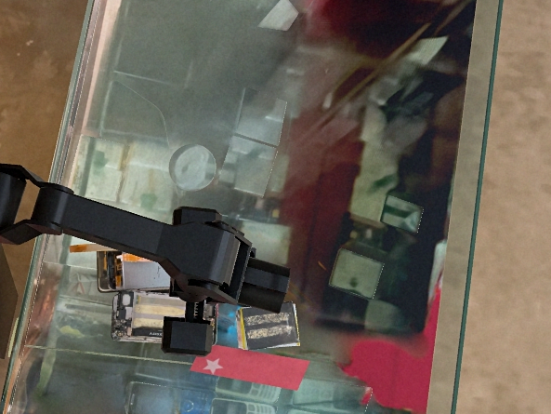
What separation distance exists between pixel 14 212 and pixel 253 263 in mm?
282

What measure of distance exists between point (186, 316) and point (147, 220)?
21.5 centimetres

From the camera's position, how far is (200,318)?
1.46m

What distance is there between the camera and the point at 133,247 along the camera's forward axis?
126.5 centimetres

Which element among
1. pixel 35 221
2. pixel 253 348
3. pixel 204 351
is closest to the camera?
pixel 35 221

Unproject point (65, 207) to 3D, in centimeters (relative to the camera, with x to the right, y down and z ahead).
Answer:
(-22.7, 0.0, 124.8)

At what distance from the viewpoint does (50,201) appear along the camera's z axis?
48.92 inches

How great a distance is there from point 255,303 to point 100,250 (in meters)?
0.37

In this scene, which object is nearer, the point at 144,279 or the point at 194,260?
the point at 194,260

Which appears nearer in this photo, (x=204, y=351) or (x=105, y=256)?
(x=204, y=351)

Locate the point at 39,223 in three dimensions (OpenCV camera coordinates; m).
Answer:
(-0.253, 0.018, 1.239)

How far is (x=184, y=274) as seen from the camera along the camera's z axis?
4.186ft

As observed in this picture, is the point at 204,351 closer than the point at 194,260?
No

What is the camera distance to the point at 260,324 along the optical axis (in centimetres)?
166.6

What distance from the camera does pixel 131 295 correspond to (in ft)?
5.38

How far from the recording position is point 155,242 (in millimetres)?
1274

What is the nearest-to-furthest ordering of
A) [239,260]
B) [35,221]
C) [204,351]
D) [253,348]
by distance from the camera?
[35,221], [239,260], [204,351], [253,348]

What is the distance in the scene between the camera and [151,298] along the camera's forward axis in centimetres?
164.8

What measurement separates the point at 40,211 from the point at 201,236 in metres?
0.18

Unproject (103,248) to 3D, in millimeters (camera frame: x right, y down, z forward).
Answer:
(-246, 60, 1653)

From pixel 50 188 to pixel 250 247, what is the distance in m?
0.25

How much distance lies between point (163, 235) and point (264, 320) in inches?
16.74

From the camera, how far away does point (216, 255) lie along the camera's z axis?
4.208 feet
